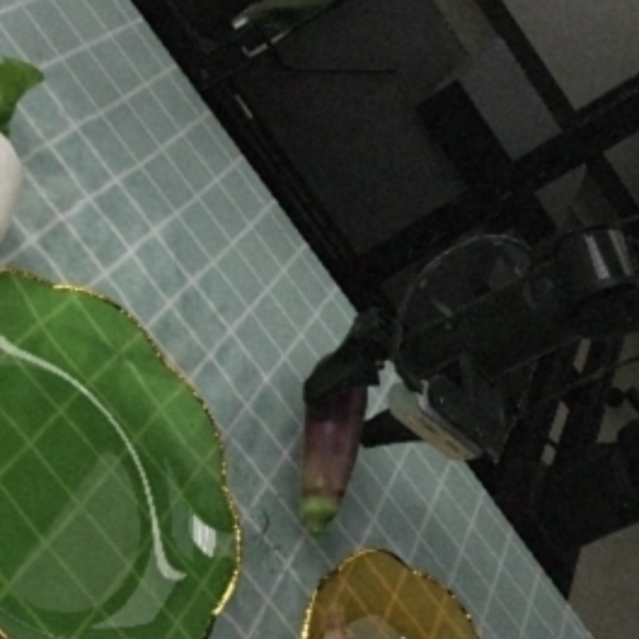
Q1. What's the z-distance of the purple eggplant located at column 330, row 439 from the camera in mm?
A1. ~901 mm

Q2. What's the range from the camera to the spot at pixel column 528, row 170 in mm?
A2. ~1099 mm

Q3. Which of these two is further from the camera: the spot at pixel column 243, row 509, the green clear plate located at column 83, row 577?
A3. the spot at pixel column 243, row 509

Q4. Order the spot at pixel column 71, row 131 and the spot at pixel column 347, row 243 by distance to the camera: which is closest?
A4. the spot at pixel column 71, row 131

